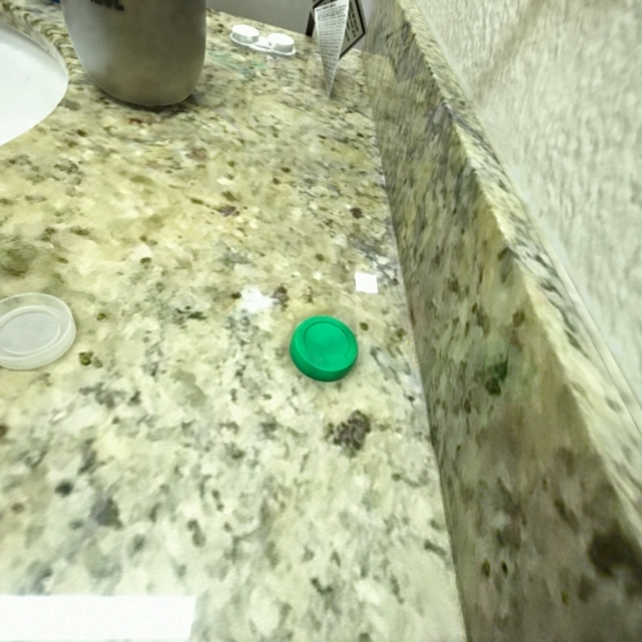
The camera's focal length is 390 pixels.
nearest to cam (the spot at pixel column 573, row 208|the printed tag located at column 344, row 17) - The spot at pixel column 573, row 208.
estimated depth of the spot at pixel column 539, row 573 - 103 mm.
farther of the spot at pixel column 65, row 429 and the spot at pixel column 22, row 177 - The spot at pixel column 22, row 177.
direct distance the spot at pixel column 539, row 573–the printed tag located at column 344, row 17 - 388 mm.
camera depth of the spot at pixel column 442, row 335 - 171 mm.
distance camera to the spot at pixel column 45, row 263 - 177 mm.
the spot at pixel column 442, row 335–the spot at pixel column 573, row 208 distance - 67 mm.
the spot at pixel column 420, row 583 depth value - 134 mm.
